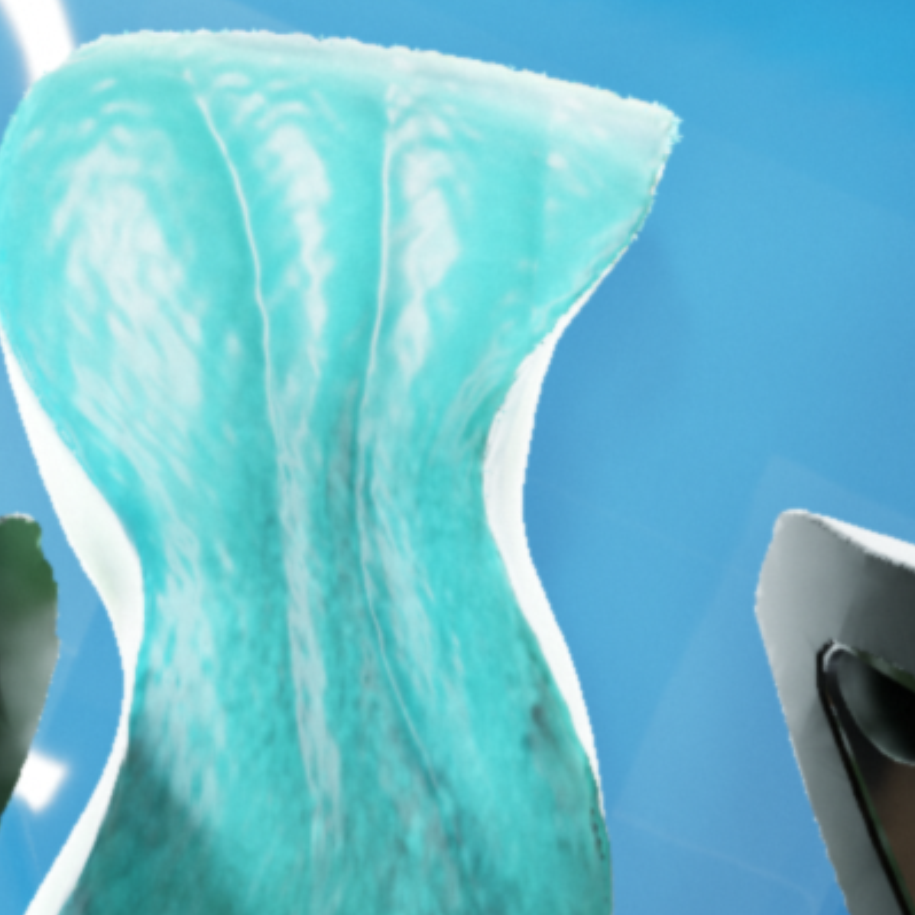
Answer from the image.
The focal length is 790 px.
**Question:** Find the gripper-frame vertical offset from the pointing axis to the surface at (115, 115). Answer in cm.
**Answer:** 4.5cm up

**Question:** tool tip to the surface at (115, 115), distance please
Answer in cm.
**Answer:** 5.6cm

